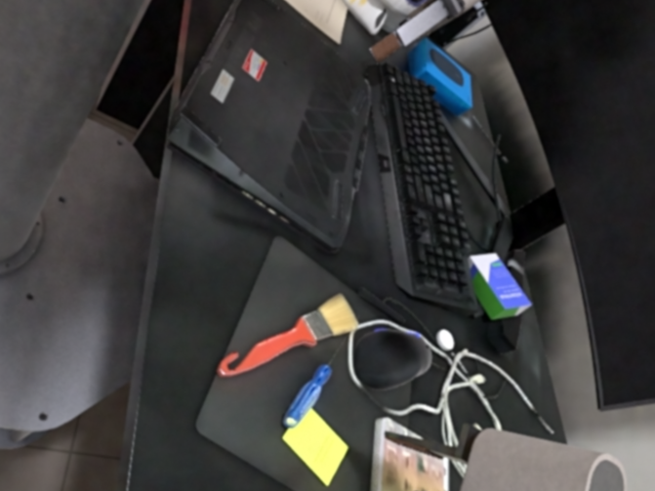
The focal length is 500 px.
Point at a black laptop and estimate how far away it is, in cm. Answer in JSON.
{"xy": [259, 64], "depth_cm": 64.5}
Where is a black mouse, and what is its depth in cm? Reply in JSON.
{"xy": [389, 369], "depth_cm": 55.4}
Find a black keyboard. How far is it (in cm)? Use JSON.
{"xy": [408, 108], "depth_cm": 83.7}
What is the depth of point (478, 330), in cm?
76.1
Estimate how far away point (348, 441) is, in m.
0.53
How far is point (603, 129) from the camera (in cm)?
78.4
